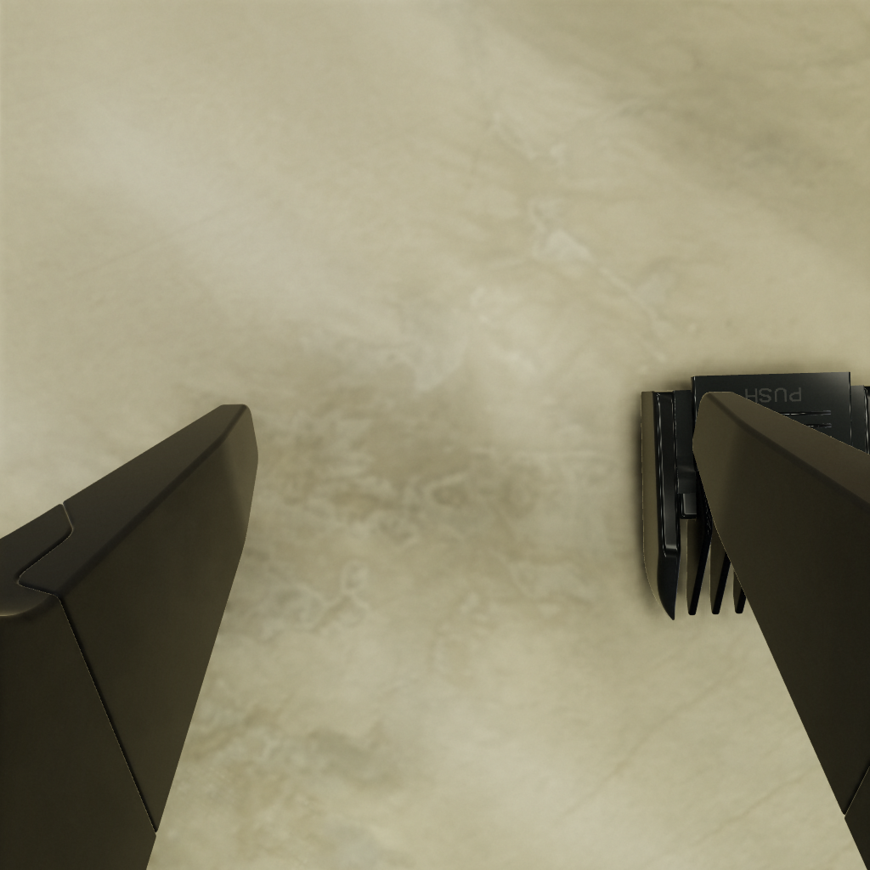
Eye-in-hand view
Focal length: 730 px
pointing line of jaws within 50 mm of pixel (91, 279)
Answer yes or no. no
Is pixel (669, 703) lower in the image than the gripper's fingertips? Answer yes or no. yes
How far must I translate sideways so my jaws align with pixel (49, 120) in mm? left by 88 mm
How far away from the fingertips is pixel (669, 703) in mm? 91 mm
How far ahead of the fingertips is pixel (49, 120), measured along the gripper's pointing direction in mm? 72 mm
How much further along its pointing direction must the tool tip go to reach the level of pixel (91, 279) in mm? 55 mm
